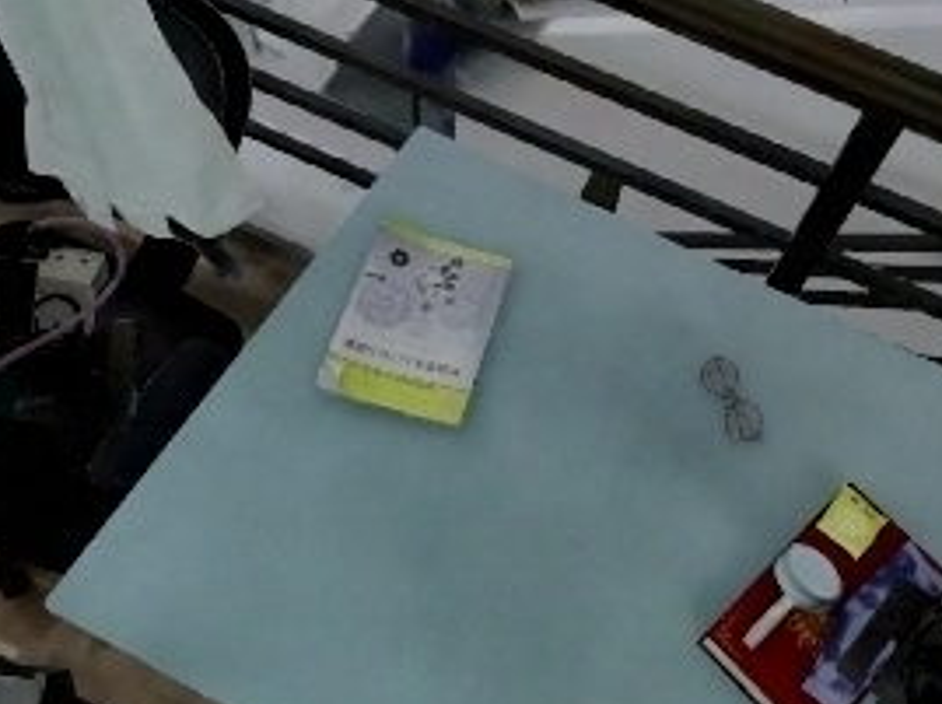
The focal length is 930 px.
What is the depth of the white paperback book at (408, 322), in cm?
121.6
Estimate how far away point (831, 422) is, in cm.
125.6
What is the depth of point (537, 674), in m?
1.044
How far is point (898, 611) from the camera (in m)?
0.780
